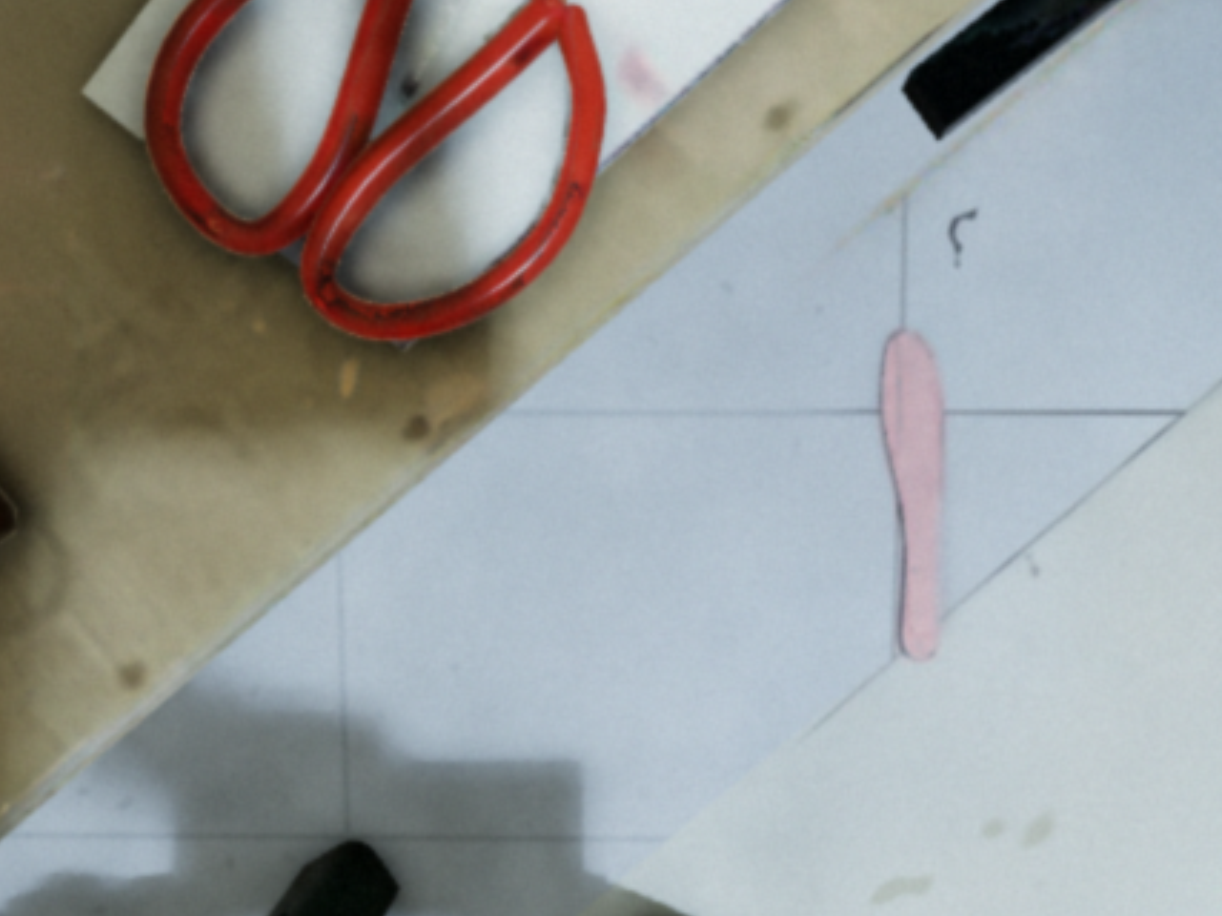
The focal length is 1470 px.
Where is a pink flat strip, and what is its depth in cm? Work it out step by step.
Location: (905, 367)
Edge pixels: (903, 335), (920, 632)
Apparent span = sqrt((920 - 903)^2 + (632 - 335)^2) = 297 px
True span ≈ 21.0 cm
Depth = focal length * true span / apparent span = 1470 * 21.0 / 297 = 103.9 cm
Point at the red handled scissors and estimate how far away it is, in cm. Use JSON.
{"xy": [336, 164], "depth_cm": 38.4}
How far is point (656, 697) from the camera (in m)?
1.068
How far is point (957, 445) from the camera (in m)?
1.041
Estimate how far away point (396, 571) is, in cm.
105.9
